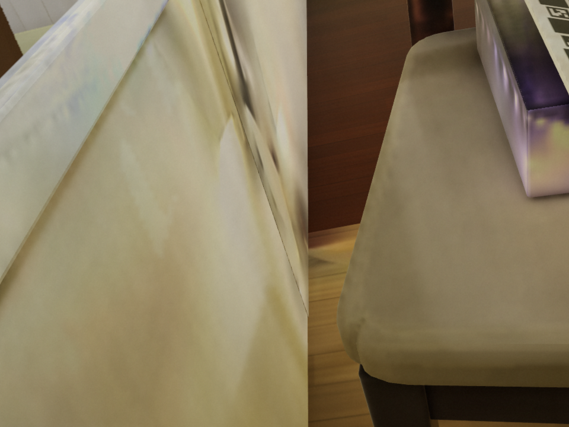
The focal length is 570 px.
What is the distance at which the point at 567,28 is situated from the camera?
1.046ft

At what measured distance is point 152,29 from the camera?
0.466 m

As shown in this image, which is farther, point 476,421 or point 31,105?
point 476,421

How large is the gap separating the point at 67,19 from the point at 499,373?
0.904ft

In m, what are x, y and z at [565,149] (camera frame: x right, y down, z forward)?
(0.149, -0.034, 0.297)

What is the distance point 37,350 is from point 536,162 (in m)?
0.265

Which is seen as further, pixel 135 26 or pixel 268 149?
pixel 268 149

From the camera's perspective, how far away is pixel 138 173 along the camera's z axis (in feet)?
1.270

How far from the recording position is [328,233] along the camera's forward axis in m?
1.098

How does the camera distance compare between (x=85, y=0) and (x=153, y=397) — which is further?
(x=153, y=397)

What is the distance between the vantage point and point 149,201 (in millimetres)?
395

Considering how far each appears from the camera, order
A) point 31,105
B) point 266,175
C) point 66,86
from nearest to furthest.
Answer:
point 31,105
point 66,86
point 266,175

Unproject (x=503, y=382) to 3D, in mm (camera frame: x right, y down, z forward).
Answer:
(103, 80, 265)

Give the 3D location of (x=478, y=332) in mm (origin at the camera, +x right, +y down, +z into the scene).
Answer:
(90, 55, 259)

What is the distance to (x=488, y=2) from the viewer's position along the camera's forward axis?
382 mm

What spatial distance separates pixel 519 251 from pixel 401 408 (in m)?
0.109

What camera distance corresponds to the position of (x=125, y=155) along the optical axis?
37.1 cm

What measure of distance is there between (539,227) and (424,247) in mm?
62

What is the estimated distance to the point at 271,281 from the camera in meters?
0.716

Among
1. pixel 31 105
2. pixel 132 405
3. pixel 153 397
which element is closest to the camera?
pixel 31 105

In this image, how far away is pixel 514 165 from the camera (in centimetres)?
34.7

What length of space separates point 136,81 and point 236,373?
0.874 feet

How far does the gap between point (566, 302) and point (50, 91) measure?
0.250 metres
